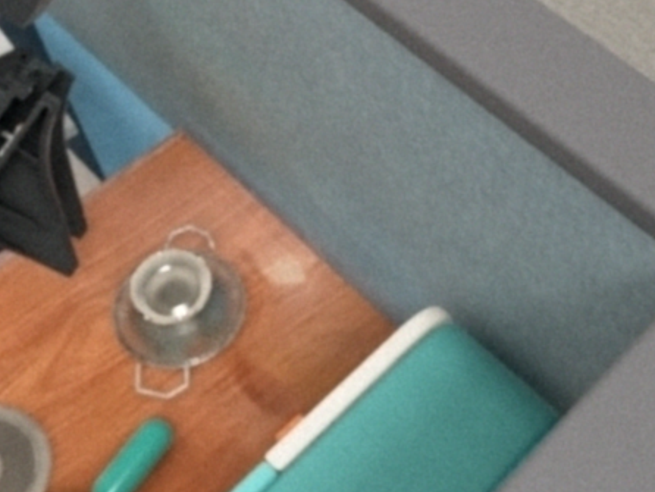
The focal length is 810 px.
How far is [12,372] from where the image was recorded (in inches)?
25.27

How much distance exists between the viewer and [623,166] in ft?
1.122

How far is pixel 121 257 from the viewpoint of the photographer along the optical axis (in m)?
0.691

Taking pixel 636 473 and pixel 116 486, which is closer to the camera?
pixel 636 473

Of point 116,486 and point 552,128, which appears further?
point 116,486

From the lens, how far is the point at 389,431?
45.7 cm

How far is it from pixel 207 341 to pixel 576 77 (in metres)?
0.374

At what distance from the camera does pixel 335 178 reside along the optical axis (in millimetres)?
566

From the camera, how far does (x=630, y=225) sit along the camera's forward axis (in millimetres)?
351

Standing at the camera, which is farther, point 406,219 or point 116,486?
point 116,486

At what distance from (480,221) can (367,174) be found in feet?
0.327

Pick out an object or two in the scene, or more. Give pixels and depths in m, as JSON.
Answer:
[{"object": "teal capsule-shaped toy", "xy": [115, 476], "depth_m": 0.573}]

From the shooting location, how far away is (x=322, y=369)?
637 millimetres

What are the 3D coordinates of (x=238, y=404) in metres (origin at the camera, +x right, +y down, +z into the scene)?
(-0.068, 0.122, 0.624)

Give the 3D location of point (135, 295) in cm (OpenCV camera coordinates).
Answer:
(-14.6, 3.9, 63.2)

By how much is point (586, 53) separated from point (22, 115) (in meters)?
0.374

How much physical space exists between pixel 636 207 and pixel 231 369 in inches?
15.04

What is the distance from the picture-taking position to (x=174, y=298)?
2.078 feet
